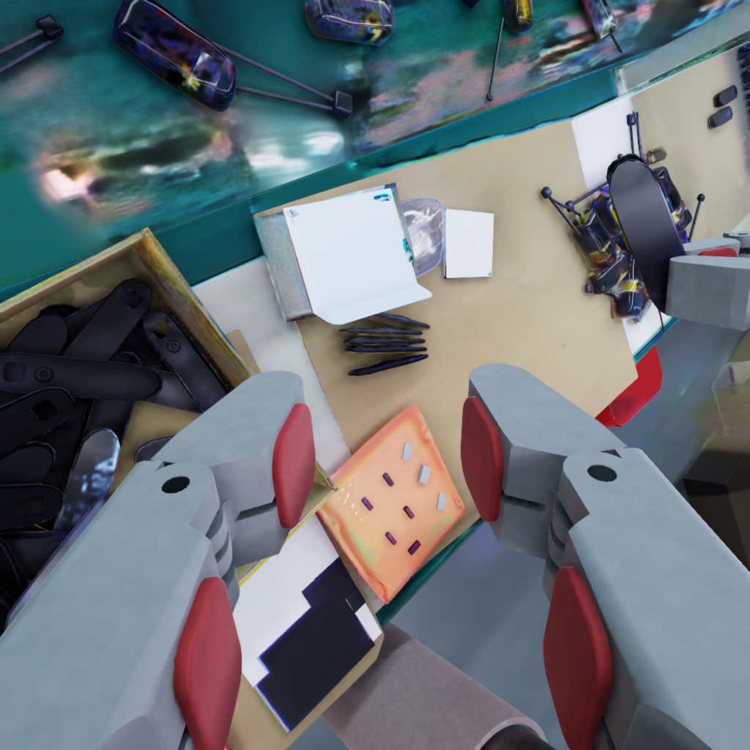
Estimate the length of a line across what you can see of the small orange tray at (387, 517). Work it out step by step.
Actual size ≈ 14.7 cm
Opposite edges: (344, 552), (443, 463)
Size in the image = √((443 - 344)² + (552 - 463)²) = 133 px
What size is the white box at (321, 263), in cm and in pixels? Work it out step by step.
Actual size ≈ 14.8 cm
Opposite edges: (271, 279), (410, 236)
Size in the image = √((410 - 271)² + (279 - 236)²) = 145 px
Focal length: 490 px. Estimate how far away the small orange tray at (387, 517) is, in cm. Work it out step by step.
Depth = focal length × actual size / size in the image = 490 × 14.7 / 133 = 54.2 cm
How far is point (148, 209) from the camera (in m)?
0.413
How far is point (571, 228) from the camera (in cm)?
71.0
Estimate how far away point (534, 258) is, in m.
0.675
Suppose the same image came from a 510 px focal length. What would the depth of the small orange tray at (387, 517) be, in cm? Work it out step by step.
Depth = focal length × actual size / size in the image = 510 × 14.7 / 133 = 56.4 cm
